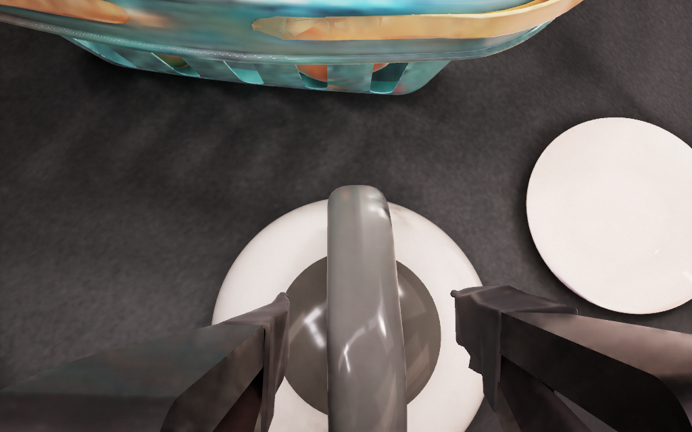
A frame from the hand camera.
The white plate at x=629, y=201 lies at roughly 26.3 cm from the camera.
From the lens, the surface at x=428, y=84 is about 27.8 cm away.
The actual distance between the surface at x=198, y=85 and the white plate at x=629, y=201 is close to 22.9 cm.
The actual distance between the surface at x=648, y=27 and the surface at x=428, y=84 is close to 12.8 cm.
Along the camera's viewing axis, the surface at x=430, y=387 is 17.9 cm out.
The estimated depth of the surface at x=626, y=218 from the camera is 26.1 cm.
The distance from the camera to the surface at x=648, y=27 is 28.8 cm.
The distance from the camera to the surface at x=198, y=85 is 27.5 cm.
